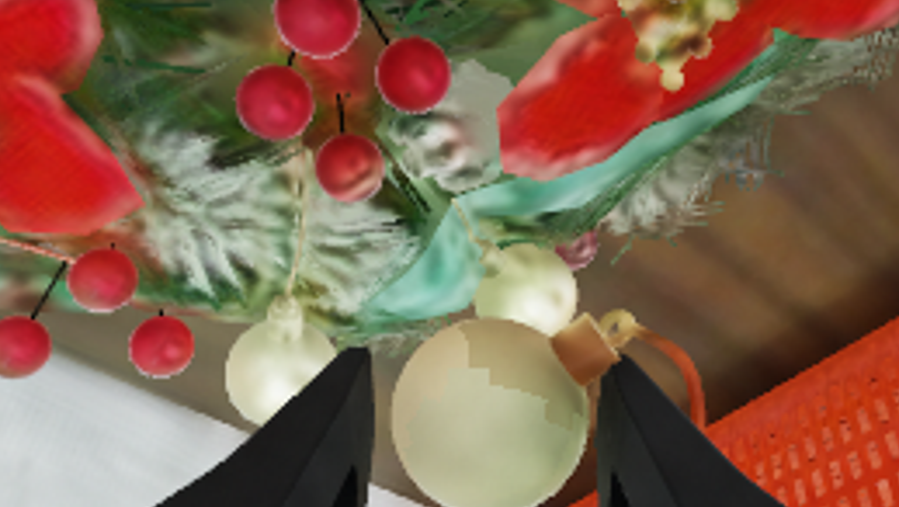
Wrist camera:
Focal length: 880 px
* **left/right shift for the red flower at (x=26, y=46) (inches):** 3.3 to the left
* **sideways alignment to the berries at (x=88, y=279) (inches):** 3.3 to the left
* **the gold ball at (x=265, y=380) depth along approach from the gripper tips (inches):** 2.0
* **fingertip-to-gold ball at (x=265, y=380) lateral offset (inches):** 1.9 to the left
